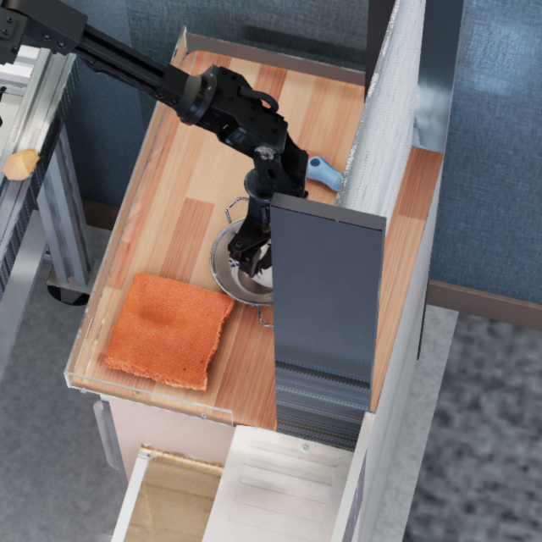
### Say the depth of pixel 493,191. Answer in a sentence.
From where the picture was taken, pixel 493,191 is about 2.08 m away.

### What depth would a depth sensor at the camera report for the orange cloth near 157,338? Answer in a sentence.
The estimated depth of the orange cloth near 157,338 from the camera is 1.69 m.

### Is pixel 257,343 less than 0.8 m away from where the picture was taken? Yes or no?
No.

### Could you tell me how far apart the orange cloth near 157,338 and pixel 518,169 really are? Answer in a sentence.
A string stretched from the orange cloth near 157,338 to pixel 518,169 would measure 0.54 m.

### Do you think pixel 472,312 or pixel 518,169 is closer to the camera? Answer in a sentence.
Comparing pixel 472,312 and pixel 518,169, the smaller distance from the camera belongs to pixel 518,169.

### Which object has the greater depth, pixel 131,506 or pixel 12,286? Answer in a sentence.
Between pixel 131,506 and pixel 12,286, the object deeper in the scene is pixel 12,286.

### Find the real distance, not the image one, between pixel 183,280 and pixel 257,343. Answer in a sentence.
The distance separating pixel 183,280 and pixel 257,343 is roughly 0.10 m.

